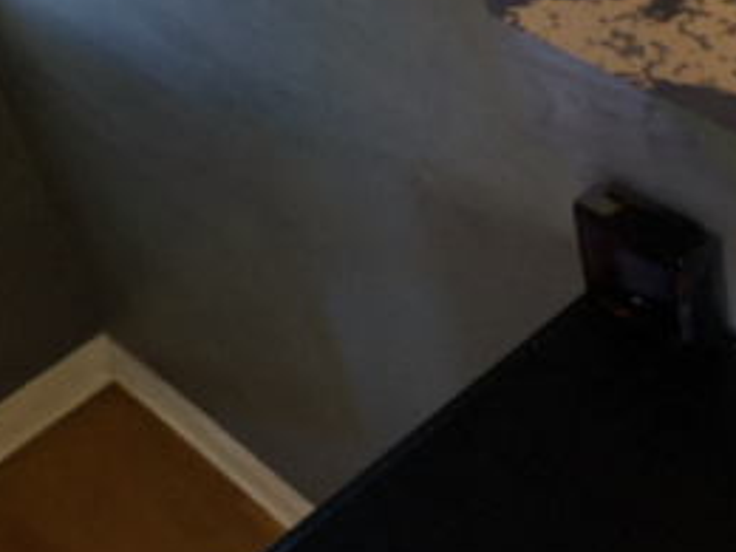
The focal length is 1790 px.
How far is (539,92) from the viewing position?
1588mm

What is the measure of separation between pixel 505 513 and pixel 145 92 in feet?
3.73

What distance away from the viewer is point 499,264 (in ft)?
6.10

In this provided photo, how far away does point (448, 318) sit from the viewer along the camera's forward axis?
2.05 m

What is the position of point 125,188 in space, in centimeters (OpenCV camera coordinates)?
(-36.7, -13.4, 274.5)

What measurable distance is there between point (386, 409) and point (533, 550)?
980 millimetres

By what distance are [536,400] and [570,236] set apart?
0.734 feet

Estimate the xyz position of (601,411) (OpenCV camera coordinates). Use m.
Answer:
(0.198, 0.116, 1.511)

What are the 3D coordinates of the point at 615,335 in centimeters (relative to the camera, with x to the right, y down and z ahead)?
(21.9, 5.3, 157.1)

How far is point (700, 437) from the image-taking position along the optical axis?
1468 millimetres

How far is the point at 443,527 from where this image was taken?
4.785 ft

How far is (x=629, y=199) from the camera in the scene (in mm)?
1519

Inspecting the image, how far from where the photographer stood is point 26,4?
8.547ft

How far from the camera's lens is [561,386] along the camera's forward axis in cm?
154.2

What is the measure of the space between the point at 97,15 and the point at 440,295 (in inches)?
26.77

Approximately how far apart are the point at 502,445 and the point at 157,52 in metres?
0.98

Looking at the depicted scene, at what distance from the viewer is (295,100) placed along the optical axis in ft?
6.67
